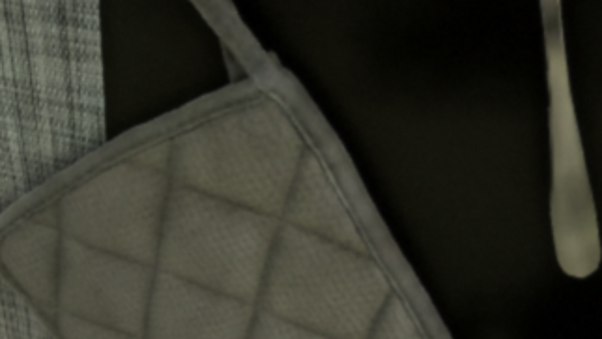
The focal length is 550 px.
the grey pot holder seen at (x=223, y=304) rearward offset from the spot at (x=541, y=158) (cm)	6
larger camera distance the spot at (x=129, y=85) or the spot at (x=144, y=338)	spot at (x=144, y=338)
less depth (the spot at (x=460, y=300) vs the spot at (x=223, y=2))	spot at (x=223, y=2)
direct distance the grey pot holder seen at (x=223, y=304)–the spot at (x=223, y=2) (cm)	14
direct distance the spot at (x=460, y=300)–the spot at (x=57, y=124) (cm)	20
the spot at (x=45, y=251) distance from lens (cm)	27
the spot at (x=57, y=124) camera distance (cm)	25
